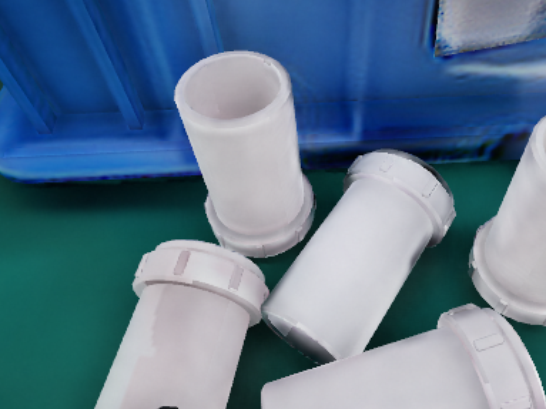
Determine the additional camera distance of the point at column 483, row 190 over the white fitting at column 347, row 406. (in centimetres)
=> 5.4 cm
Determine the additional camera distance of the point at column 368, row 123 over the point at column 535, row 339. (in centimetres)
=> 2.7 cm
Determine the additional camera distance of the point at column 468, row 161 over the point at column 545, row 10. (in centimetres)
=> 3.2 cm
Determine the additional camera distance of the point at column 415, row 117 over the point at column 161, row 254. (in centimetres)
=> 3.2 cm
Can you estimate how far the point at column 535, row 339 is from the white fitting at column 347, row 406 in centimetres?
=> 5.8 cm
distance from the point at column 161, row 254 to the point at column 415, row 117 in centimetres?
=> 8.1 cm
